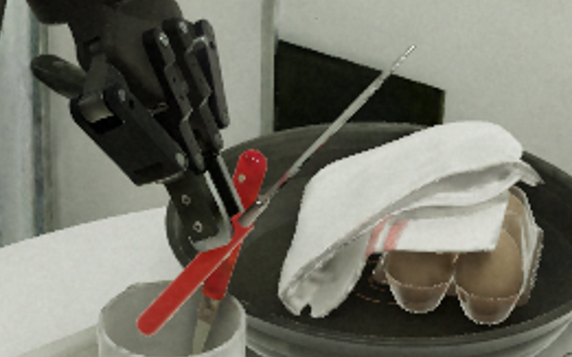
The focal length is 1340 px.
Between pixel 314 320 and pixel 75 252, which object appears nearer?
pixel 314 320

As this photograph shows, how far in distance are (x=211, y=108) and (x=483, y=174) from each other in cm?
28.9

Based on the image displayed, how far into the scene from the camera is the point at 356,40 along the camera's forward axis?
1320 millimetres

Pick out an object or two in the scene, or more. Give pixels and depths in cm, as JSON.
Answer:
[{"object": "white towel", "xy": [435, 167], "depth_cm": 91.3}, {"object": "red handled knife", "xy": [187, 285], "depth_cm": 66.3}]

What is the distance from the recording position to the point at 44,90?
64.50 inches

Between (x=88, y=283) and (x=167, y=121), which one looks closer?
(x=167, y=121)

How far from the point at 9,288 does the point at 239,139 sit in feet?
1.85

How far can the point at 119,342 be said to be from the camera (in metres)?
0.77

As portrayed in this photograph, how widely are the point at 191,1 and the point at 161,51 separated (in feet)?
2.80

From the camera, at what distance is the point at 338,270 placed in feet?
3.09

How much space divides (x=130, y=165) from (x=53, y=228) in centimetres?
117.6

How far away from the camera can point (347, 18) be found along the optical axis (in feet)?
4.32

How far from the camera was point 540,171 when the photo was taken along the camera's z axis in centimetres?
101.4

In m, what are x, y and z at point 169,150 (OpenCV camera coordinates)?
(-0.052, -0.013, 0.604)

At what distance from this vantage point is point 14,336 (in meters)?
0.90

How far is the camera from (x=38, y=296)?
37.09 inches

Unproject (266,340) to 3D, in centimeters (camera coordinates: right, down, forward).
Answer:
(-1.2, 10.1, 84.1)
